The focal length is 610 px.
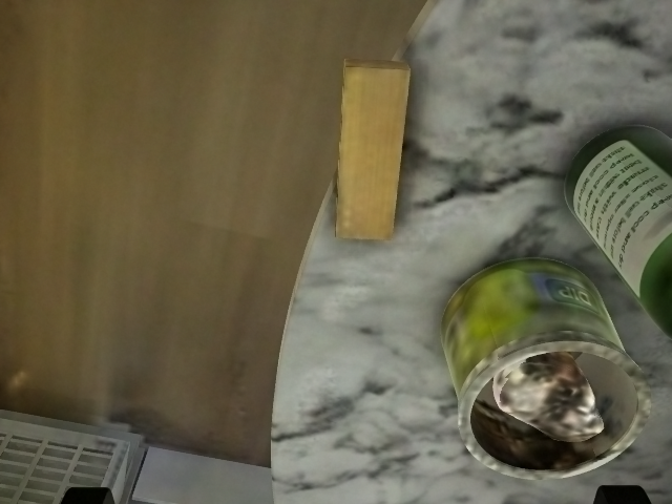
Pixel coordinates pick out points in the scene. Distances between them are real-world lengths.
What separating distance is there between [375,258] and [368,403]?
9.4cm

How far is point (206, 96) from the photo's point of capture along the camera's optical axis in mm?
1002

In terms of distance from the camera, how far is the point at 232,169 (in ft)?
3.500

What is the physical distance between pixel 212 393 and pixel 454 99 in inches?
46.54

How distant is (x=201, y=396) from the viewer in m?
1.333

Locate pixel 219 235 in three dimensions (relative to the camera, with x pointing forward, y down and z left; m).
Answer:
(1.133, -0.030, 0.216)

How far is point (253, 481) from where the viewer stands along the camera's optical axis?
1403 millimetres

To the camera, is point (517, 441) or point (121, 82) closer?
point (517, 441)

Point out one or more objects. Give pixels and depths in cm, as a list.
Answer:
- open round can (557, 358): 25.9 cm

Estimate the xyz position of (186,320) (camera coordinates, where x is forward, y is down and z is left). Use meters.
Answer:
(1.231, 0.139, 0.303)

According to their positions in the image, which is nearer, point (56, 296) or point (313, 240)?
point (313, 240)

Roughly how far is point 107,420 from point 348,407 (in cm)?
119.0

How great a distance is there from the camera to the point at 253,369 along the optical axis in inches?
50.97

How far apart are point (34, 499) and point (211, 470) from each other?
40.9 centimetres

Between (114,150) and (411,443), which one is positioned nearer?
(411,443)

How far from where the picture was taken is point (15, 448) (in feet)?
3.790

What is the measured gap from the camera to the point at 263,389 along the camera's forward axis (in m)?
1.323

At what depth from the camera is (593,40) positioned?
0.790ft
